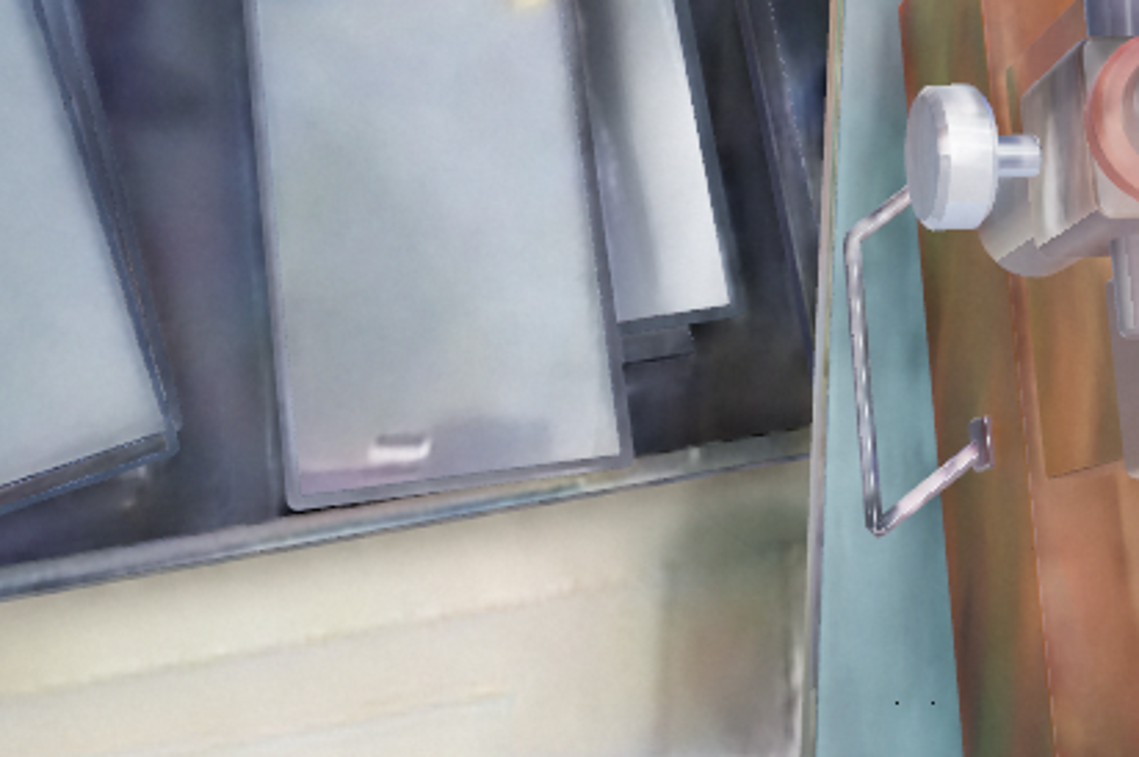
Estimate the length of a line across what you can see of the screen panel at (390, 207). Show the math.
True size ≈ 15.4 cm
Endpoints: (262, 219), (599, 189)
Apparent size = √((599 - 262)² + (219 - 189)²) = 338 px
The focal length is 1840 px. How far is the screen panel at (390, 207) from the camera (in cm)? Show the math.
Distance from the camera = focal length · true size / apparent size = 1840 · 15.4 / 338 = 83.8 cm
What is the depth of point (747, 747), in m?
0.849
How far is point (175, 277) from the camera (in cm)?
84.2
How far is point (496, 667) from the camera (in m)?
0.843
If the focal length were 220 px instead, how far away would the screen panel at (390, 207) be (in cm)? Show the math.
Distance from the camera = focal length · true size / apparent size = 220 · 15.4 / 338 = 10.0 cm
